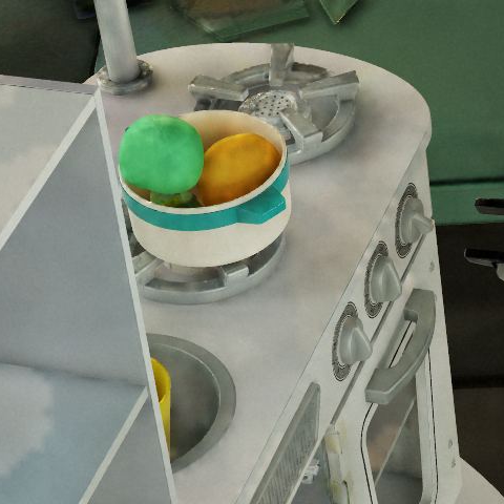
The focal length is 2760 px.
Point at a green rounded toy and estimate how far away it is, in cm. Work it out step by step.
Location: (166, 142)
Opposite edges: (120, 143), (203, 164)
Apparent size = sqrt((203 - 120)**2 + (164 - 143)**2) = 86 px
True size ~ 6.1 cm
Distance from the camera = focal length * true size / apparent size = 2760 * 6.1 / 86 = 195.8 cm
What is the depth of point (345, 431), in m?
2.061
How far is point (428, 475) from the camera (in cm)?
230.2
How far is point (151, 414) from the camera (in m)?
1.727
